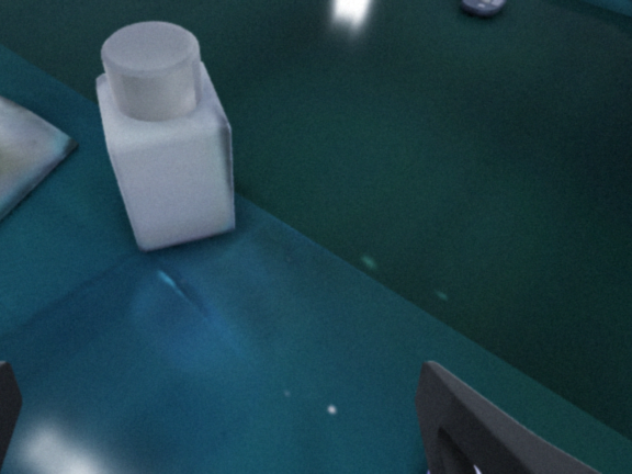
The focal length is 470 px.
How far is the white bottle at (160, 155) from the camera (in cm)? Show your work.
Physical span ≈ 5.4 cm
Edges: (112, 165), (231, 141)
Span in pixels = √((231 - 112)² + (165 - 141)²) = 121 px
Depth = focal length × physical span / span in pixels = 470 × 5.4 / 121 = 21.0 cm
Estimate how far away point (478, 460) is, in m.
0.086
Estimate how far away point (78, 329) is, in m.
0.233
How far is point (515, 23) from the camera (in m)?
0.424
